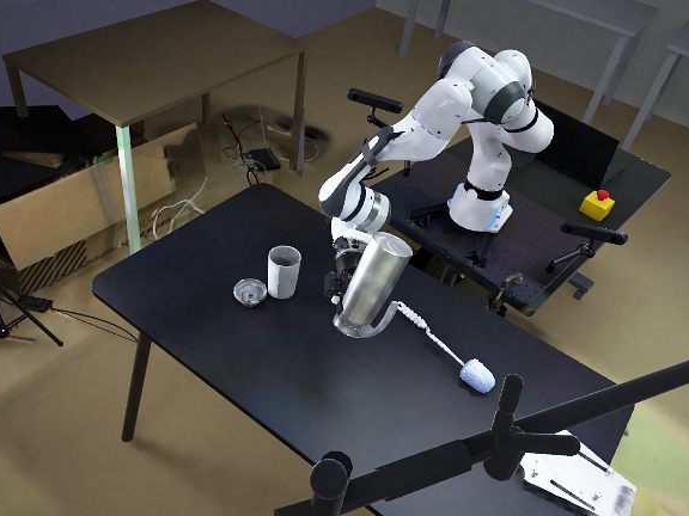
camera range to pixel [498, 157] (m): 1.69
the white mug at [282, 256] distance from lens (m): 1.61
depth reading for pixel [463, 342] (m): 1.60
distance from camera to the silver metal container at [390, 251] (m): 1.24
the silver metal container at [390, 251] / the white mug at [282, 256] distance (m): 0.45
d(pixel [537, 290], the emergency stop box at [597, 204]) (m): 0.51
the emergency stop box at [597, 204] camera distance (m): 2.03
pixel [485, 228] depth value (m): 1.82
